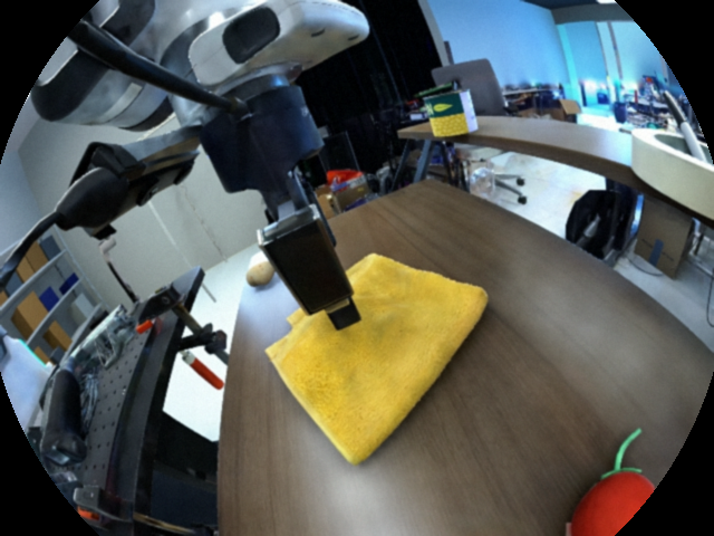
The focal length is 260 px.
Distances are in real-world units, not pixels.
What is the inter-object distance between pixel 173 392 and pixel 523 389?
1.860 metres

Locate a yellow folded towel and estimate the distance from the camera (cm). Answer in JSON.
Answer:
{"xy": [338, 377], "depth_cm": 19.4}

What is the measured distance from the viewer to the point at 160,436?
7.96 inches

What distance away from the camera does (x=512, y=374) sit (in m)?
0.159

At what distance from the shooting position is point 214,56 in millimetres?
78

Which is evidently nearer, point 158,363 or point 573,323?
point 573,323

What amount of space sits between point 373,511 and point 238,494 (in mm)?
117

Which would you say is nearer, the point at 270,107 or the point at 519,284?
the point at 270,107

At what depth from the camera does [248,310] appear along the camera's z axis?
1.191 feet

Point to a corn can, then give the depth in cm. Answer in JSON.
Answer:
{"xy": [460, 118], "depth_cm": 26.2}

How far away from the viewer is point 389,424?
0.152m

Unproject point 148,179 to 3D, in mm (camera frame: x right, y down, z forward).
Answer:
(-119, -51, 107)

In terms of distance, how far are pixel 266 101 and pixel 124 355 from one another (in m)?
0.365

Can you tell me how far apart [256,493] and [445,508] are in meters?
0.145

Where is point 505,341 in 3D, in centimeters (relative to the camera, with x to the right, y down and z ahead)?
(12.5, 6.1, 18.4)

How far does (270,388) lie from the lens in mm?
231

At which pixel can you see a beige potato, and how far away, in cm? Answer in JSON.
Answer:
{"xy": [257, 273], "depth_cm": 38.9}

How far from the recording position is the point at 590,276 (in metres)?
0.187

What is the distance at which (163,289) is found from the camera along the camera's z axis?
10.18 inches

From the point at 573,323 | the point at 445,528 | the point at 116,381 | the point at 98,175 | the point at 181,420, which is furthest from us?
the point at 181,420
